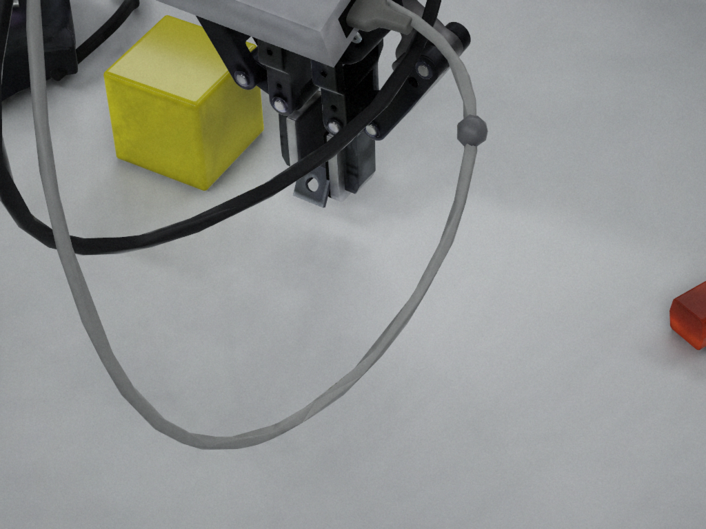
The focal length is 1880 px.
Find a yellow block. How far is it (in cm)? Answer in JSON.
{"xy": [188, 114], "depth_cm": 80.5}
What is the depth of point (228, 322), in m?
0.775
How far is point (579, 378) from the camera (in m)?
0.747
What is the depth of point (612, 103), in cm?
87.0
